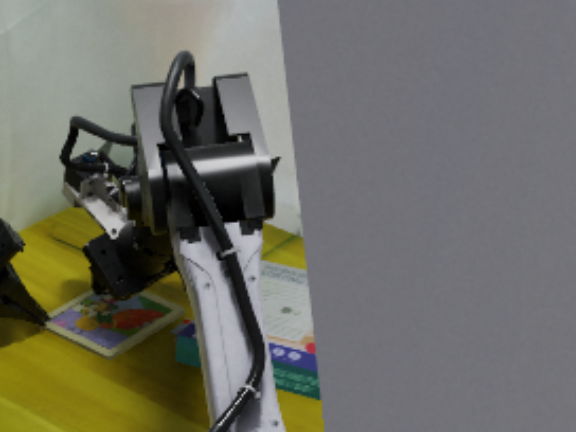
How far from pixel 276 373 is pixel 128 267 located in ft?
0.596

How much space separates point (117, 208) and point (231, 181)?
432 mm

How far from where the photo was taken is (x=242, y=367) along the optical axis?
113.0cm

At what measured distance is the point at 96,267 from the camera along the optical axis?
154.5 cm

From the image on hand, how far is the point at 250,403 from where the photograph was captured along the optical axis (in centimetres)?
112.5

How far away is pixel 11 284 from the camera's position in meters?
1.557

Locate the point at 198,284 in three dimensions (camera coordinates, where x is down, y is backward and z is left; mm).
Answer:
(49, -1142, 65)

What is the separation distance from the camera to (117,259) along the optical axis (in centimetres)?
155.2

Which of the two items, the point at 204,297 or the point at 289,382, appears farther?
the point at 289,382

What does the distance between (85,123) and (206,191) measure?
1.164ft

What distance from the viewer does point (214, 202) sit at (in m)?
1.156

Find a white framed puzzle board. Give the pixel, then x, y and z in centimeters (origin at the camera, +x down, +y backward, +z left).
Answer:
[100, 350], at (13.2, -157.6, 18.4)

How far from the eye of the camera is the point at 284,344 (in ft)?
5.014

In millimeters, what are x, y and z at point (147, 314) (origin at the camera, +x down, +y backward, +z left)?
(101, -1628, 143)

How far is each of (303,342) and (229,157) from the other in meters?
0.407

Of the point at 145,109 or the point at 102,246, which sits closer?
the point at 145,109

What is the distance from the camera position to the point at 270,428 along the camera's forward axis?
3.688ft
